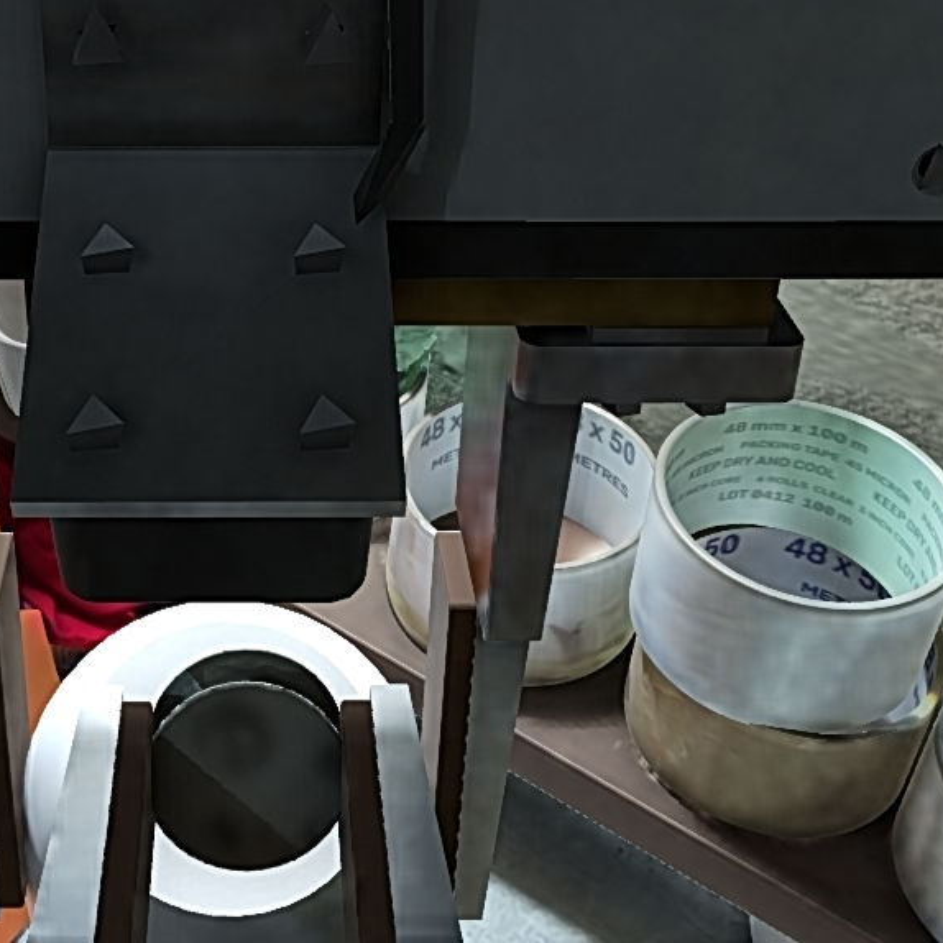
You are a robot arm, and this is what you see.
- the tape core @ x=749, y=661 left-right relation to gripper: right
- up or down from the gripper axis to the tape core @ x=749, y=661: down
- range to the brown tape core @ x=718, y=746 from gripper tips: 30.5 cm
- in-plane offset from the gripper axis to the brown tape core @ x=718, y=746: 12.7 cm right, 18.3 cm down
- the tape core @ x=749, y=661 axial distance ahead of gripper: 20.0 cm
